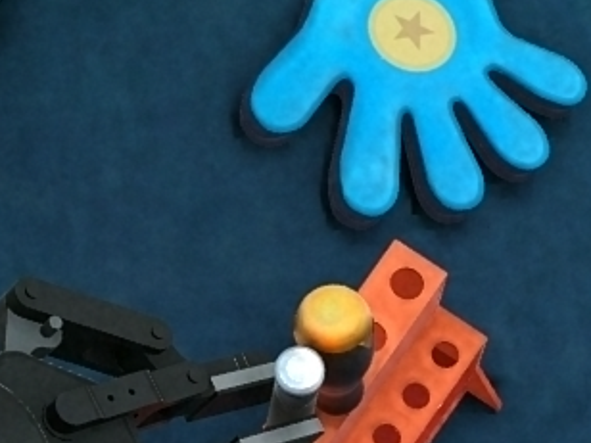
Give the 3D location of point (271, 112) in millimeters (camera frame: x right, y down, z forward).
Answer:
(-9, -43, 2008)

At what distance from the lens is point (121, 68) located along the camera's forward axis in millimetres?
2037

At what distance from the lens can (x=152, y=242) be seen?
2015 mm

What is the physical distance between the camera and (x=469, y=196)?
2002mm

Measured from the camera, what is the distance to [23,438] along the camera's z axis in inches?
64.47

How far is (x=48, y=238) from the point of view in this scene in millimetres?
2013

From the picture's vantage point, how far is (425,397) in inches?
77.70

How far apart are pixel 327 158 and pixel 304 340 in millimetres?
243

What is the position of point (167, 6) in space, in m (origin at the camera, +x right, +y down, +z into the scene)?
(-0.051, -0.086, 2.046)

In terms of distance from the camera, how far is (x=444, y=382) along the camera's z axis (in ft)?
6.346

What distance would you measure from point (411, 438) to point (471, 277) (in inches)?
4.39

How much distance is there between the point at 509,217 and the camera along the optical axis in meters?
2.026

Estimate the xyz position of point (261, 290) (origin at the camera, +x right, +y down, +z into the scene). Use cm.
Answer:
(-1.3, 2.7, 201.2)

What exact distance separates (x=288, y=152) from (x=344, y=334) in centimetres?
24.9

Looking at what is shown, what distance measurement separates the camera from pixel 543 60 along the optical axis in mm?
2021
